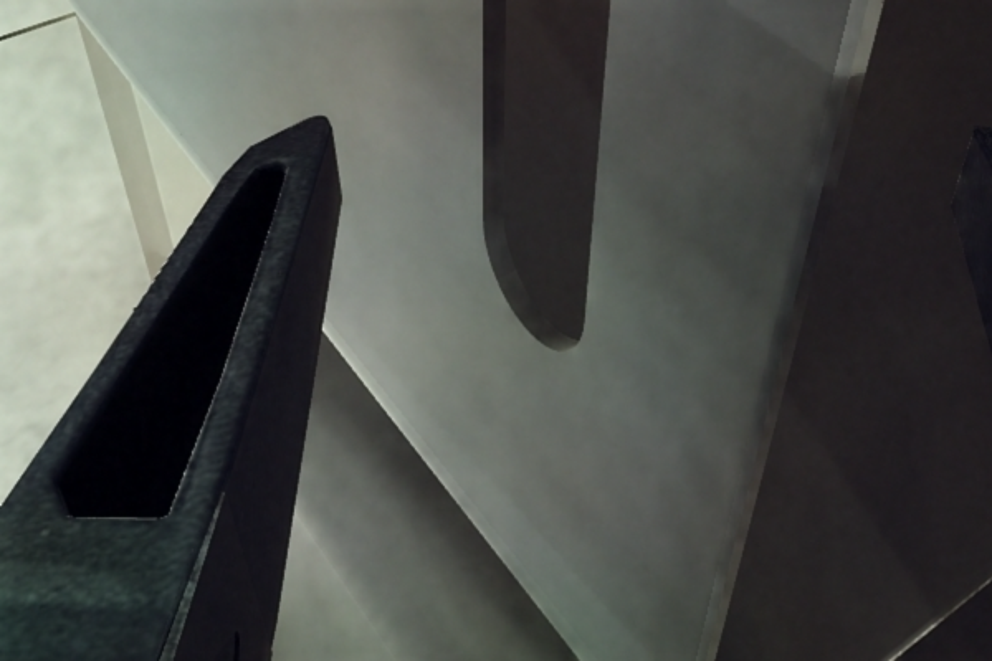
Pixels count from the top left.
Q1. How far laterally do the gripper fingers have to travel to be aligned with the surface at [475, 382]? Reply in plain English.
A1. My estimate is 0.019 m to the left.

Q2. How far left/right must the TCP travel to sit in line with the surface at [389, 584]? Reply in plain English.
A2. 0.053 m to the left, more or less.

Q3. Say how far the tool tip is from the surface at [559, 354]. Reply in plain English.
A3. Something like 0.035 m.

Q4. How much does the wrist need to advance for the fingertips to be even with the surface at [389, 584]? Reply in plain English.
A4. Approx. 0.103 m.

